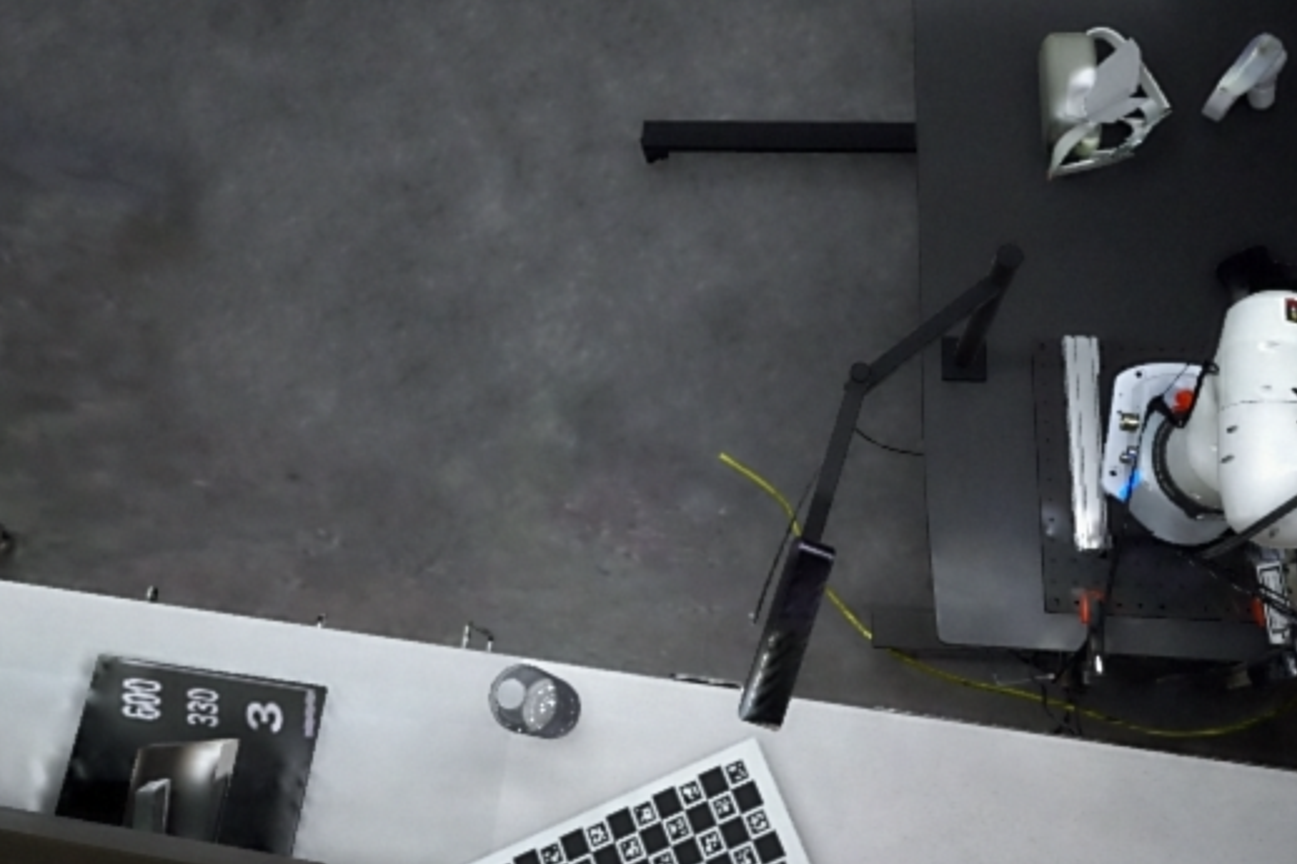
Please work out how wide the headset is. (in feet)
Approx. 0.6 feet
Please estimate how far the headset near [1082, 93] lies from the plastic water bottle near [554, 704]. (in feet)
Approx. 3.5 feet
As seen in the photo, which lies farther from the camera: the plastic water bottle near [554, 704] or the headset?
The headset
